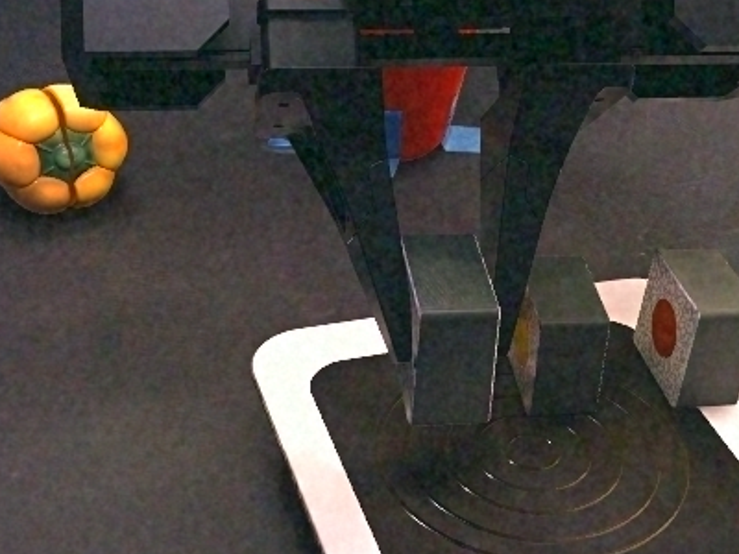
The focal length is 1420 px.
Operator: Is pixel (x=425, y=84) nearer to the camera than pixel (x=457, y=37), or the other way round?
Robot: Pixel (x=457, y=37)
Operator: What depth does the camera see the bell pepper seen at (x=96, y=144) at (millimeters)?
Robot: 563 mm
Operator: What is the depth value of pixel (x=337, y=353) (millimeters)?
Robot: 452 mm
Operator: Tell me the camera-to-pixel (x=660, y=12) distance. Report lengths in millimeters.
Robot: 376 mm
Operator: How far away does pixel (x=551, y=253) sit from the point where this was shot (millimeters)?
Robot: 568 mm
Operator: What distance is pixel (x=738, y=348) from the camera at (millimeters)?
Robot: 422 mm
